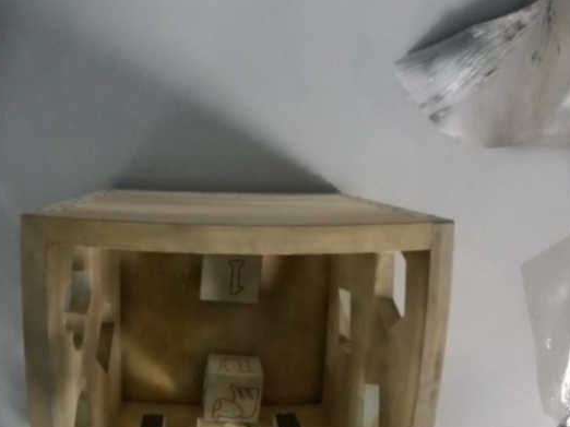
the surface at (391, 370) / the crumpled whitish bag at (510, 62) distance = 21.4 centimeters
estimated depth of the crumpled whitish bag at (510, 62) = 29.8 centimeters
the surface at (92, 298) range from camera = 21.0 centimeters
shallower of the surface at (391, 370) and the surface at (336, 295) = the surface at (391, 370)
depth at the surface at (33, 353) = 14.7 centimeters
